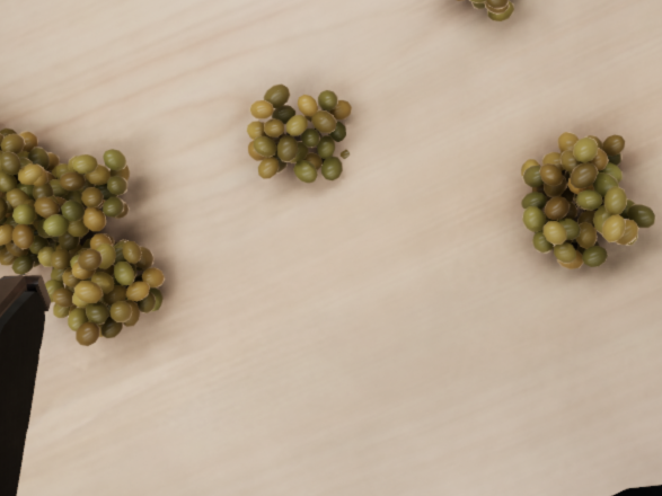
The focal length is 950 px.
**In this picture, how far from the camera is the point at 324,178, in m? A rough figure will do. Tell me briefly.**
The range from the camera to the point at 324,178 is 0.19 m.

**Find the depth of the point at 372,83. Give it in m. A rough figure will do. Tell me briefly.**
Relative to the camera, the point at 372,83 sits at a depth of 0.19 m.

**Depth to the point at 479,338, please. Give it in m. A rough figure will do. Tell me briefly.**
The depth of the point at 479,338 is 0.18 m.

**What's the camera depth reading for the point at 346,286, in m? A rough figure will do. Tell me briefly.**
From the lens, the point at 346,286 is about 0.19 m away.

